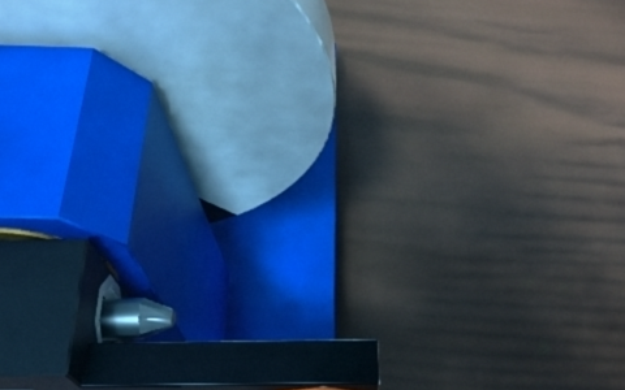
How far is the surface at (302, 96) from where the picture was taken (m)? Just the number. 0.120
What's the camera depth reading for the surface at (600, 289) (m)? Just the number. 0.181
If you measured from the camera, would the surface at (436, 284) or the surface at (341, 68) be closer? surface at (436, 284)
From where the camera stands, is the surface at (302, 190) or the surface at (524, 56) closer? surface at (302, 190)
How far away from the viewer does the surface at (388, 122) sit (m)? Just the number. 0.204
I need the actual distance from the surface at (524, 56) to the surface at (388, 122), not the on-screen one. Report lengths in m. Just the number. 0.046
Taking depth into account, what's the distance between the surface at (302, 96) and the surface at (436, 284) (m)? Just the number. 0.076
